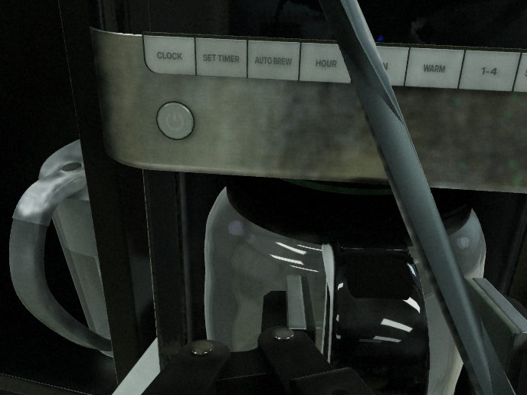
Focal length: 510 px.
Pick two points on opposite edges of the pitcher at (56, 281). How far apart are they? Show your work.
True span: about 15.6 cm
Edges: (40, 178), (65, 337)
Apparent span = sqrt((65 - 40)^2 + (337 - 178)^2) = 161 px
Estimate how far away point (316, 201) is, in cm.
21.3
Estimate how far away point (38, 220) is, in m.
0.43
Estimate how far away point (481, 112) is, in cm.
16.0
